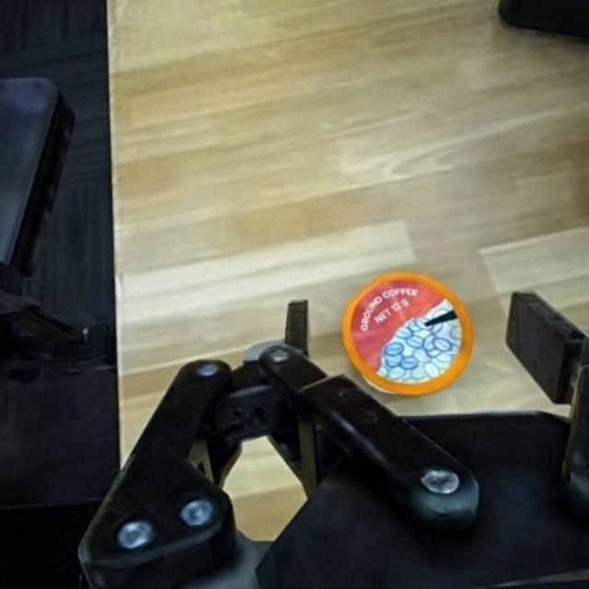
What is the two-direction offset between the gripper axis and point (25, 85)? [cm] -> 23.0 left / 8.7 up
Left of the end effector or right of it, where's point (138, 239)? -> left
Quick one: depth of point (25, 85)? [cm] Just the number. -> 29.5
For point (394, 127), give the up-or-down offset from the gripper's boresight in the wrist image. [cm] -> 6.2 up
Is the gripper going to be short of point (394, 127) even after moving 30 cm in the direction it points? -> nope
